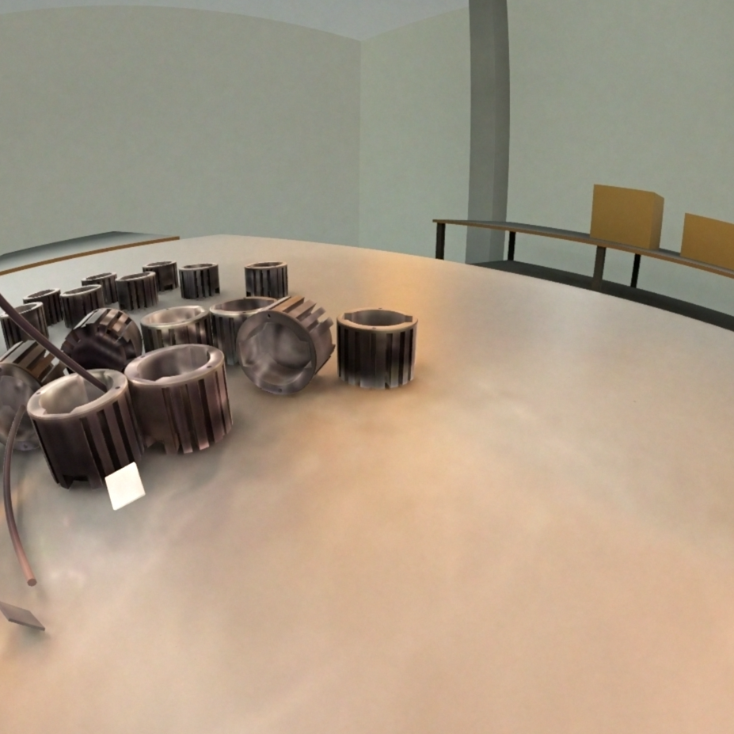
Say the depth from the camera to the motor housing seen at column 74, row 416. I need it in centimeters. 13.4
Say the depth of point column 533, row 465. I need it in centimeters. 17.4
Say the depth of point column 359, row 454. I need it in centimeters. 18.4
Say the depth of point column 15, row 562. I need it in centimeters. 10.2
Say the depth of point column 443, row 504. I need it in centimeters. 15.3
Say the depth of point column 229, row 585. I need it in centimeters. 11.3
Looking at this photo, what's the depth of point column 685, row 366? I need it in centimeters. 29.0
